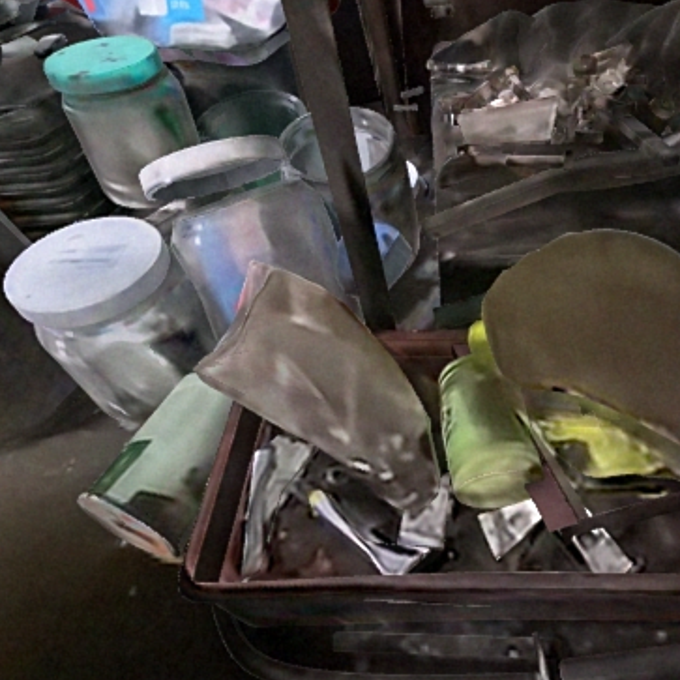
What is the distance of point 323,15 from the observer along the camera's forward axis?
0.238m

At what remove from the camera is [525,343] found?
26.5 centimetres

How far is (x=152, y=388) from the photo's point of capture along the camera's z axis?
0.394 metres

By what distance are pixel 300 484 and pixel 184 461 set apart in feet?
0.232

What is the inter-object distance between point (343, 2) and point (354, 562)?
628 millimetres

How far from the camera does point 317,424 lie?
0.301 m

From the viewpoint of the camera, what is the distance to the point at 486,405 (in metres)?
0.293

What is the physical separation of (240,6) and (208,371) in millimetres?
372

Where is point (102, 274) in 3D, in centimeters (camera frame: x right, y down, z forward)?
(-14.0, -4.1, 35.0)

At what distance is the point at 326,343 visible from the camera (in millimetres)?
278

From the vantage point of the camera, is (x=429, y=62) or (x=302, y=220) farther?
(x=429, y=62)

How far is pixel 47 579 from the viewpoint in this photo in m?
0.372

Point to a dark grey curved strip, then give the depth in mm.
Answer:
(278, 669), 295 mm

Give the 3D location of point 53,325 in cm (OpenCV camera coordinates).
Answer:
(-16.2, -1.0, 34.2)

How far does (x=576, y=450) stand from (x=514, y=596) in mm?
82

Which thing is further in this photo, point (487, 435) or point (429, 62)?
point (429, 62)

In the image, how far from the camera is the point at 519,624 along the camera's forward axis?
0.975 feet

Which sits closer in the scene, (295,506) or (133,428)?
(295,506)
